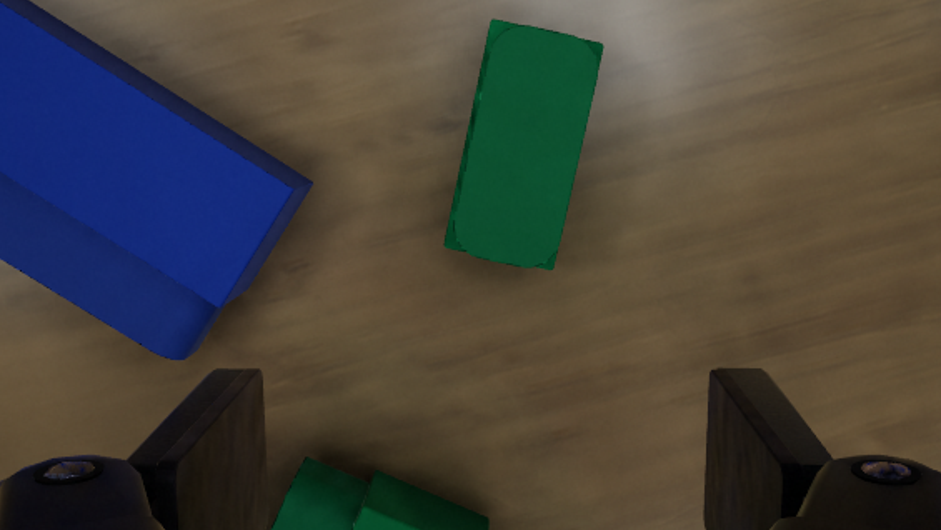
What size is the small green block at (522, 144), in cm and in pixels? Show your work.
True size ≈ 6.0 cm
Opposite edges: (498, 263), (547, 30)
Size in the image = √((547 - 498)² + (263 - 30)²) = 238 px
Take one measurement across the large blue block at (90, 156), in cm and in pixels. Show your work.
True size ≈ 6.2 cm
Opposite edges: (18, 269), (144, 73)
Size in the image = √((144 - 18)² + (269 - 73)²) = 233 px
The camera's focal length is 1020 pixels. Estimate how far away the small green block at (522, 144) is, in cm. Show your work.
Distance from the camera = focal length × true size / size in the image = 1020 × 6.0 / 238 = 25.7 cm
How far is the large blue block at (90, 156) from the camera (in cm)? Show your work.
Distance from the camera = focal length × true size / size in the image = 1020 × 6.2 / 233 = 27.1 cm
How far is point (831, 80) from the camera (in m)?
0.297
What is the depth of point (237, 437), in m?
0.122
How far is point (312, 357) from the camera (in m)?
0.307
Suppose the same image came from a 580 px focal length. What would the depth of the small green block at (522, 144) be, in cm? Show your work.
Distance from the camera = focal length × true size / size in the image = 580 × 6.0 / 238 = 14.6 cm
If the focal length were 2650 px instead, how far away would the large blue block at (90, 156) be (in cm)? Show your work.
Distance from the camera = focal length × true size / size in the image = 2650 × 6.2 / 233 = 70.5 cm
